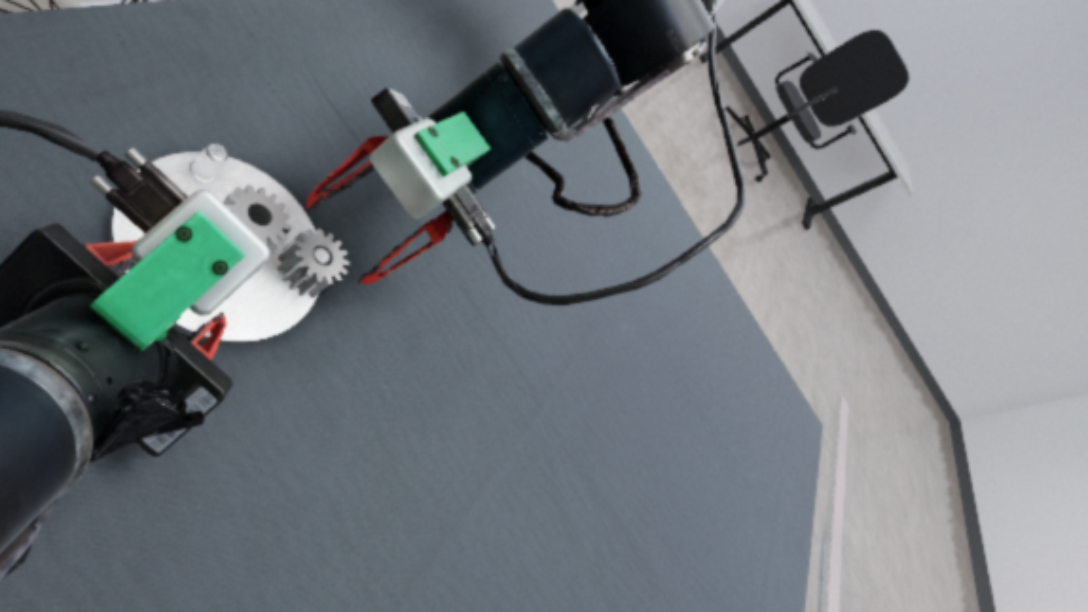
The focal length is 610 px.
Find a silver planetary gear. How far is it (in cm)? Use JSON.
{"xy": [317, 281], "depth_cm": 40.8}
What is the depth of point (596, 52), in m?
0.35
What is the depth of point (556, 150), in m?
0.77
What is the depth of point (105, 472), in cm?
31.4
